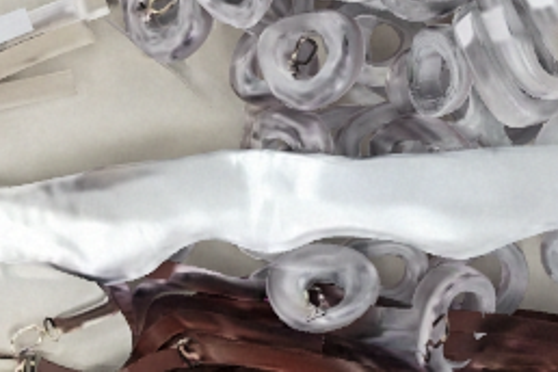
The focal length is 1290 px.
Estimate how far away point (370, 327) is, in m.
1.121
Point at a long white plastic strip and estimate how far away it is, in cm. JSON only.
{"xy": [102, 210], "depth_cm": 114.4}
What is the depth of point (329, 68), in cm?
105.1
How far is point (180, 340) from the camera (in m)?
1.147
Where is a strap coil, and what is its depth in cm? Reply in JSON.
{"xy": [189, 40], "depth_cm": 110.0}
